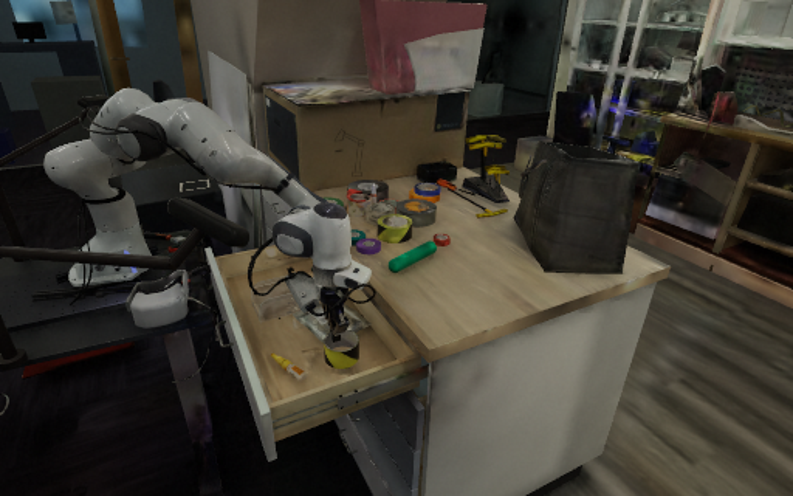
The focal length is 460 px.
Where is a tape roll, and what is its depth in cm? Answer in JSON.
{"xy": [330, 357], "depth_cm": 110.0}
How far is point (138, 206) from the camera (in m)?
2.049
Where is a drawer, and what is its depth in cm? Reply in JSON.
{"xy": [363, 459], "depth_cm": 153.1}
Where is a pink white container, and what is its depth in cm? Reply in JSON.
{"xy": [448, 58], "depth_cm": 191.2}
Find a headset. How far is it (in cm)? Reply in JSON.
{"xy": [146, 306], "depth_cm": 119.4}
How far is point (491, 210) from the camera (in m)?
1.671
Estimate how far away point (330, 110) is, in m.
1.703
